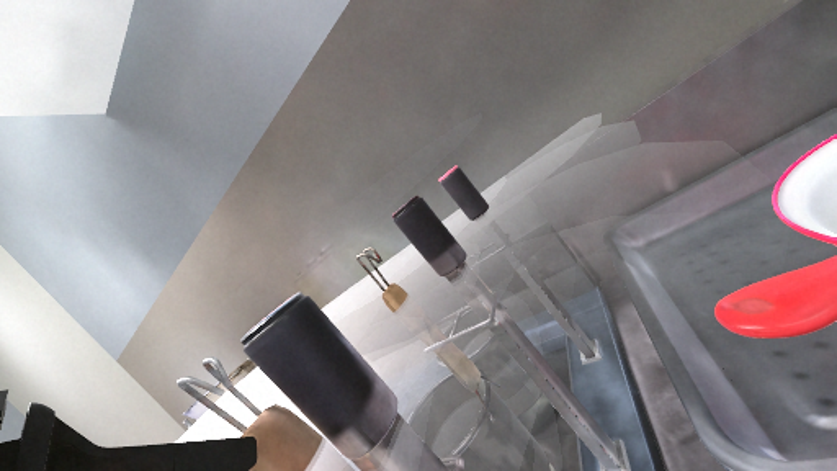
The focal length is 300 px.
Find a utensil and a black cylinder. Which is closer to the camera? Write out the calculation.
Utensil: pixel (278, 444), depth ≈ 17.0 cm
Black cylinder: pixel (435, 236), depth ≈ 26.2 cm
Comparison: 17.0 < 26.2
Answer: utensil
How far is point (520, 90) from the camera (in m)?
0.53
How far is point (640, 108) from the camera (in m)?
0.45
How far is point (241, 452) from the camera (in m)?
0.13
